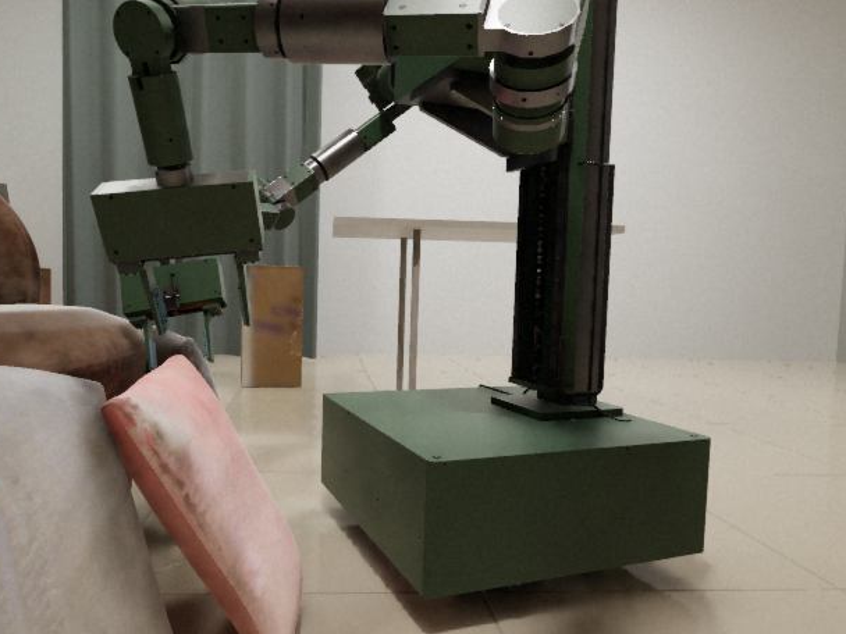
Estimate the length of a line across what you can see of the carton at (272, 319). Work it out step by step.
Physical span: about 54.6 cm
Edge pixels: (272, 265), (272, 387)
Apparent span = 387 - 265 = 122 px
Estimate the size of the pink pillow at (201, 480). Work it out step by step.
Physical span: about 37.1 cm
Edge pixels: (139, 381), (294, 630)
Apparent span = sqrt((294 - 139)^2 + (630 - 381)^2) = 293 px
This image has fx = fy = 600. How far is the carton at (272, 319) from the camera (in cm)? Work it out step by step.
Depth = focal length * physical span / apparent span = 600 * 54.6 / 122 = 268.5 cm
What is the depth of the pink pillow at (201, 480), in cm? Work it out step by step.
Depth = focal length * physical span / apparent span = 600 * 37.1 / 293 = 76.0 cm
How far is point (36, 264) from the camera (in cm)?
127.2
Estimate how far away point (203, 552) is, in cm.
72.7
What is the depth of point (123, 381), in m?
0.91
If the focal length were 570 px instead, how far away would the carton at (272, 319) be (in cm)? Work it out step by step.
Depth = focal length * physical span / apparent span = 570 * 54.6 / 122 = 255.1 cm
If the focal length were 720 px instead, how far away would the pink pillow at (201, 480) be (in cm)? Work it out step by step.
Depth = focal length * physical span / apparent span = 720 * 37.1 / 293 = 91.2 cm
